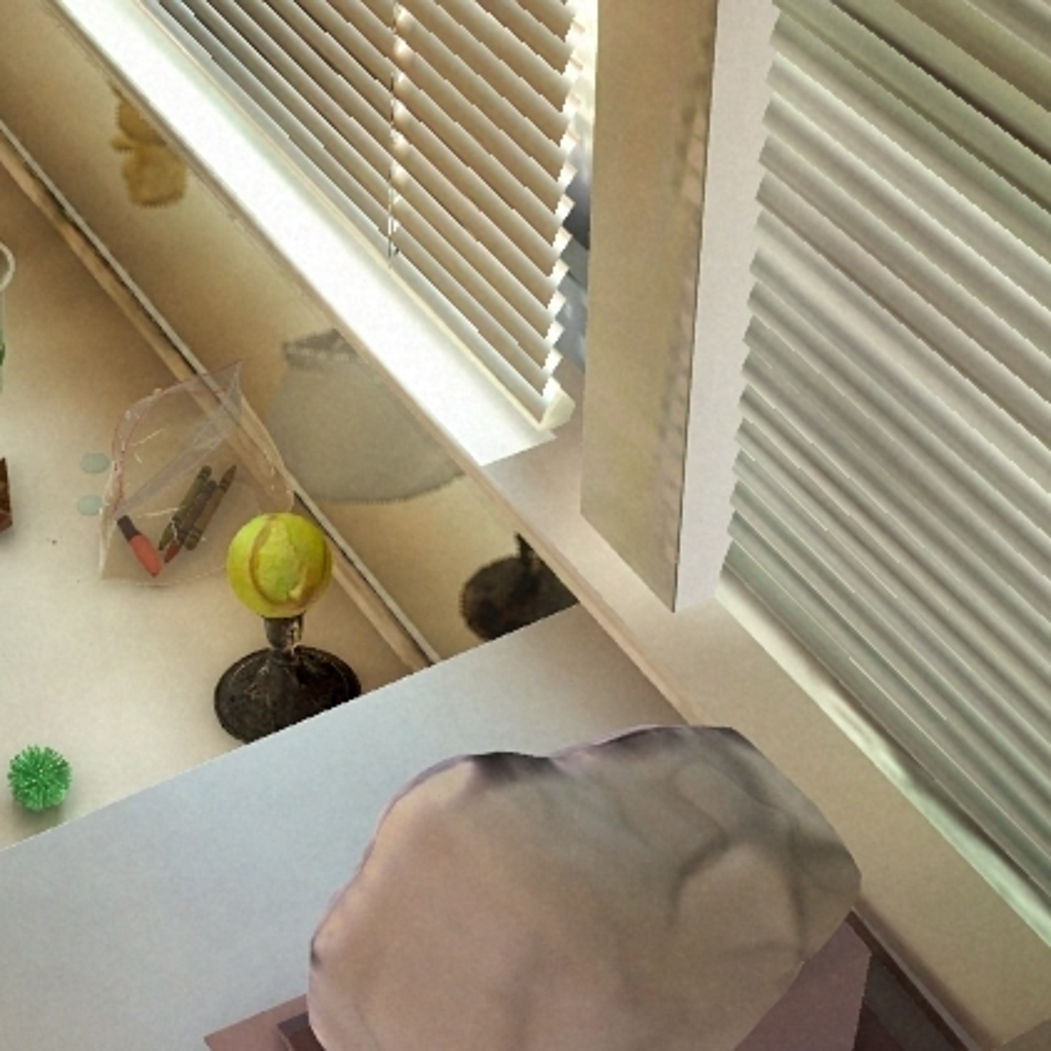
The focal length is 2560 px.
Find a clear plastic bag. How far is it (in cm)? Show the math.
Location: (188, 499)
Edge pixels: (99, 513), (275, 445)
Span in pixels = sqrt((275 - 99)**2 + (513 - 445)**2) = 189 px
Real span ~ 12.6 cm
Distance = focal length * real span / span in pixels = 2560 * 12.6 / 189 = 170.7 cm
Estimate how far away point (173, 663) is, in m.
1.663
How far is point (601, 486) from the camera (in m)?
1.295
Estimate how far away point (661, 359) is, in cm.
119.0
